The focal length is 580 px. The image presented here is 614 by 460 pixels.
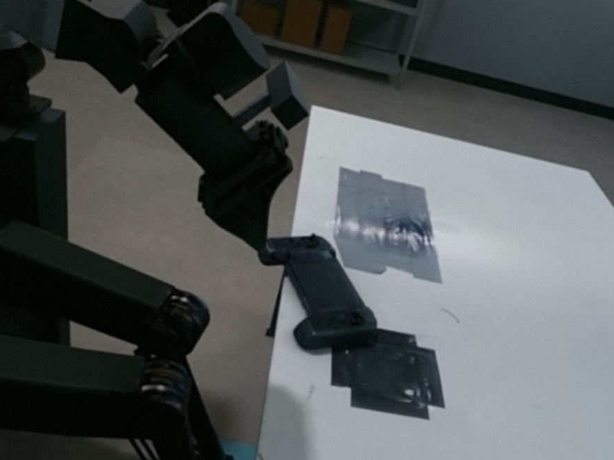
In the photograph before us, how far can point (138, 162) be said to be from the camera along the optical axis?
2.508m

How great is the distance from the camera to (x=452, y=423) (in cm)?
72.1

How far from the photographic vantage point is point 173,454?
1103 millimetres

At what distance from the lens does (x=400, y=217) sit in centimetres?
110.7

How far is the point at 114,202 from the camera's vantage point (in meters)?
2.238

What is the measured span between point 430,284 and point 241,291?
1118 millimetres

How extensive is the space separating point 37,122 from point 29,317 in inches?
14.57

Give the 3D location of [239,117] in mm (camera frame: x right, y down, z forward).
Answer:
(-65, -108, 558)

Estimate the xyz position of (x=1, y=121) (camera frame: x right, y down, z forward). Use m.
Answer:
(-0.555, -0.197, 1.076)

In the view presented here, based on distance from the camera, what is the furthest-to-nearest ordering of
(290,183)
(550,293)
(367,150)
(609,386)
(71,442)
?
(290,183), (71,442), (367,150), (550,293), (609,386)

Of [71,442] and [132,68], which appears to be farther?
[71,442]

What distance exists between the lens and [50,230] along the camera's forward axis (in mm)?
1224

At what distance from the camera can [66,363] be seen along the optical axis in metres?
0.920

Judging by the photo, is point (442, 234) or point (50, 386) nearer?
point (50, 386)

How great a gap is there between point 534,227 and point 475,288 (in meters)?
0.313

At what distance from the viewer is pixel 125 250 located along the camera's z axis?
2.027 meters

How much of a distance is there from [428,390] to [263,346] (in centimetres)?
108.7

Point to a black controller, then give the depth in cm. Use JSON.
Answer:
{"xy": [328, 317], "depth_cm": 78.9}
